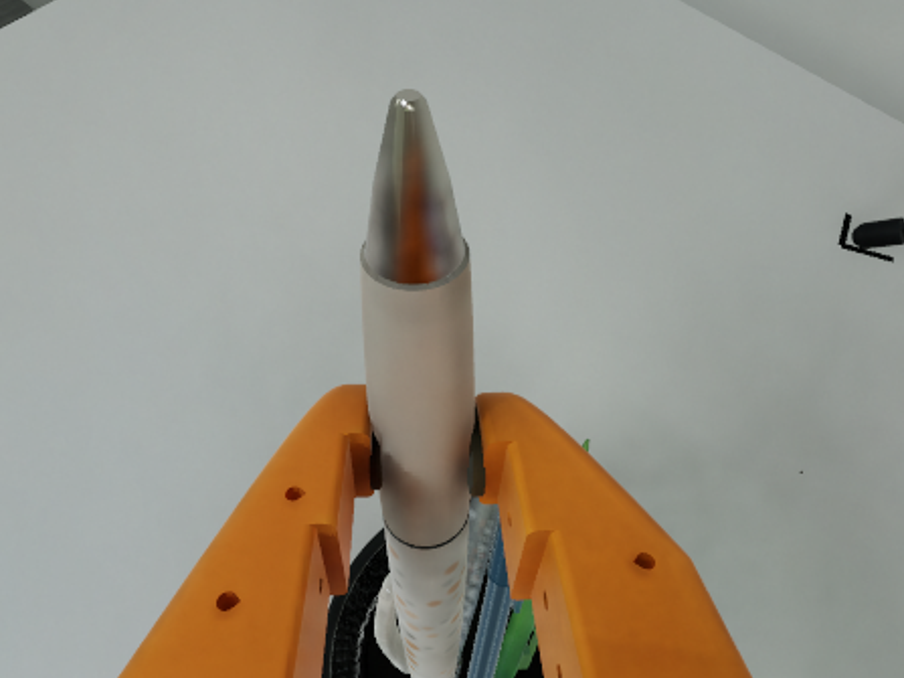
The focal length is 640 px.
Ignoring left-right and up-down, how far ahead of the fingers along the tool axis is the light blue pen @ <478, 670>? 22 millimetres.
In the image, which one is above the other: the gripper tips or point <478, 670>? The gripper tips.
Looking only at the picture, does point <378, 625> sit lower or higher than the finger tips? Lower.
